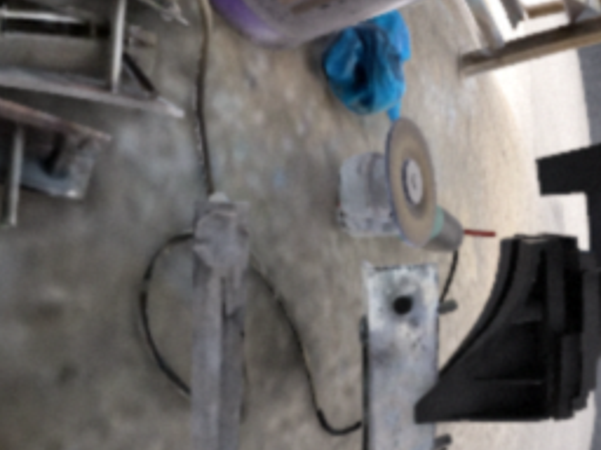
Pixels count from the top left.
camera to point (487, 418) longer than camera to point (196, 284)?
yep
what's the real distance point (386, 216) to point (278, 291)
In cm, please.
About 11.1cm apart.
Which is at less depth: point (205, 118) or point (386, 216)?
Pretty sure it's point (205, 118).
